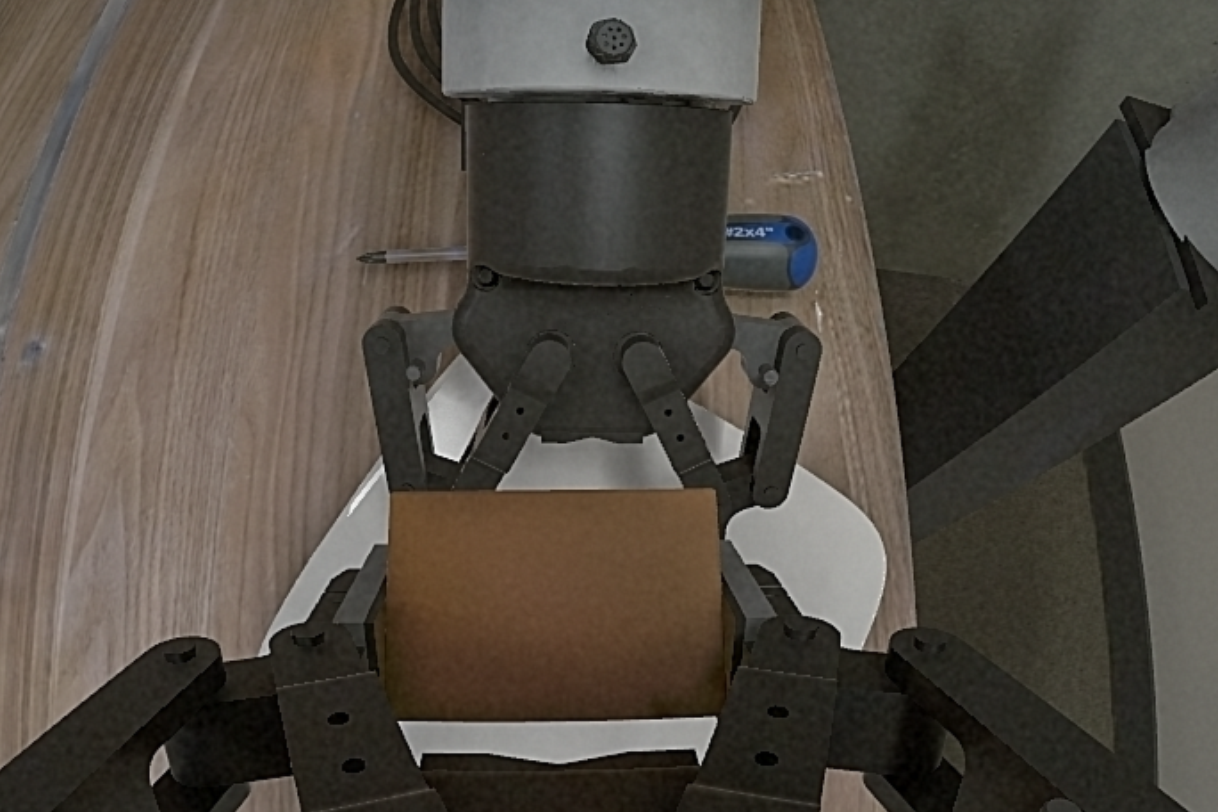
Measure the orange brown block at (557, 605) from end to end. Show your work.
Real size: about 5.4 cm
Endpoints: (386, 607), (722, 604)
Size in pixels = sqrt((722 - 386)^2 + (607 - 604)^2) = 336 px
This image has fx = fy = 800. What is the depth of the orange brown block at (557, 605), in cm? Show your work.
Depth = focal length * real size / size in pixels = 800 * 5.4 / 336 = 12.9 cm
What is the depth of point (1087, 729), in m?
1.177
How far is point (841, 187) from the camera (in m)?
0.393
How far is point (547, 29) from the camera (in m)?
0.163
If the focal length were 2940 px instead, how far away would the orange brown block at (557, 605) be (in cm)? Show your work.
Depth = focal length * real size / size in pixels = 2940 * 5.4 / 336 = 47.3 cm
